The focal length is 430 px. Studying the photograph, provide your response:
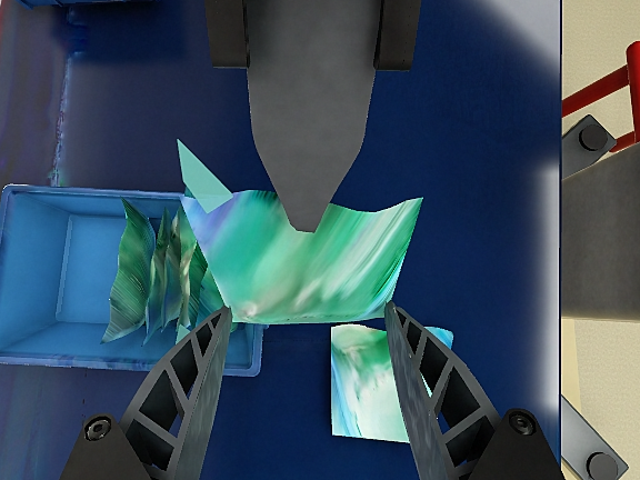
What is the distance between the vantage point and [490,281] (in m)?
0.281

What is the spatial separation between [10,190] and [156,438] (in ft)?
0.639

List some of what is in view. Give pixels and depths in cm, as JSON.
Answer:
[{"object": "green bag", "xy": [286, 268], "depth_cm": 13.7}]

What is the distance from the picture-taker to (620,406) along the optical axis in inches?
39.25

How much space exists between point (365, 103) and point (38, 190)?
0.217 meters

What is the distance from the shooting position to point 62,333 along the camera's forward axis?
0.248 m

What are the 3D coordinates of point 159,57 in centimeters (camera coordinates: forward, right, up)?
(29.6, -11.2, 12.7)

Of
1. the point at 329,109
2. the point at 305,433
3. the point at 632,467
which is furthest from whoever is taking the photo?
the point at 632,467

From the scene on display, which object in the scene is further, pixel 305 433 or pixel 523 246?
pixel 523 246

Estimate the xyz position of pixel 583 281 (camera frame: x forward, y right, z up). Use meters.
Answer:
(0.331, 0.199, -0.032)

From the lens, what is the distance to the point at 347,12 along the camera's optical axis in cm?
7.7

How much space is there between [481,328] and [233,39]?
0.250 m

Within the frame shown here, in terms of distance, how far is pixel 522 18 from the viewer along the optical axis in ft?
1.013

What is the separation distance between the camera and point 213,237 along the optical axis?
13.4 centimetres

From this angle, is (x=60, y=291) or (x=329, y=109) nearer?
(x=329, y=109)

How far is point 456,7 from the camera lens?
30.9 cm

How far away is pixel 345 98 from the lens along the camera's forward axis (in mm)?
89

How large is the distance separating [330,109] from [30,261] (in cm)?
23.4
